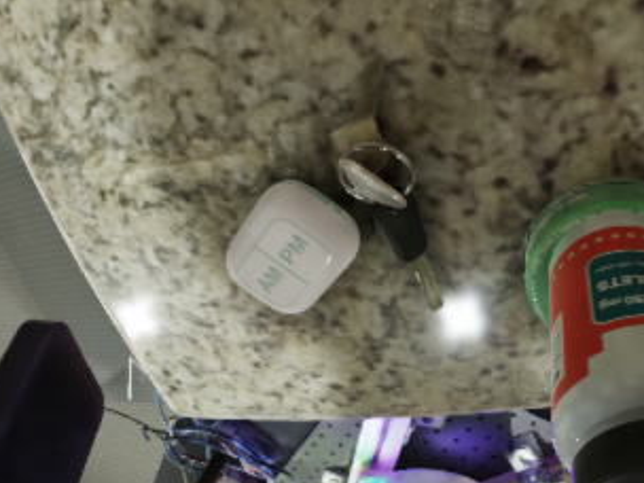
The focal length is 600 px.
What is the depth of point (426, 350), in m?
0.27
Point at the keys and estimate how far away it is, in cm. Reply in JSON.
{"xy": [409, 242], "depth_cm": 23.2}
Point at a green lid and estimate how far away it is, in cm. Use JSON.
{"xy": [551, 225], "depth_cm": 21.4}
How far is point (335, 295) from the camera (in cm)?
26.6
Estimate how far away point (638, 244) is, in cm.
18.3
